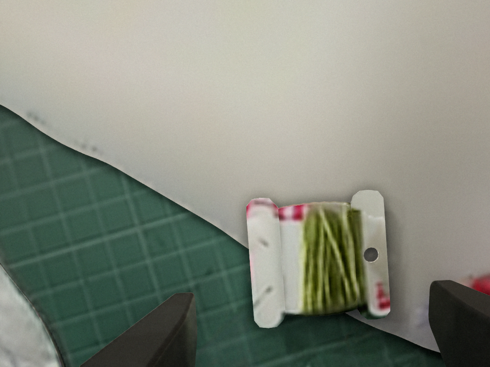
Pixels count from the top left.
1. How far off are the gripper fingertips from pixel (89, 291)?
7.4 centimetres
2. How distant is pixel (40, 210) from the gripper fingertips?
8.7 centimetres
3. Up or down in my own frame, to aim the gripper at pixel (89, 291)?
down
